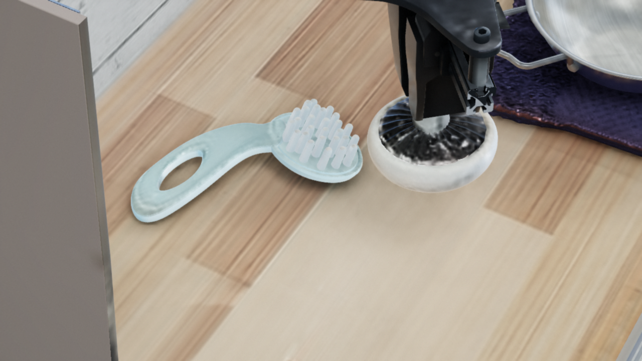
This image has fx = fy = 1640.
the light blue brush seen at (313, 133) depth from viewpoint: 685 millimetres
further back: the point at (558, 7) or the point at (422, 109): The point at (558, 7)
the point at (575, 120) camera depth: 701 millimetres
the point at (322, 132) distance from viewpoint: 674 millimetres
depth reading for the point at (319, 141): 668 millimetres
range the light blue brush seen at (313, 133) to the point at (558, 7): 134 millimetres
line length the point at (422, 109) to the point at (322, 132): 103 millimetres
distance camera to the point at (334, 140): 671 millimetres
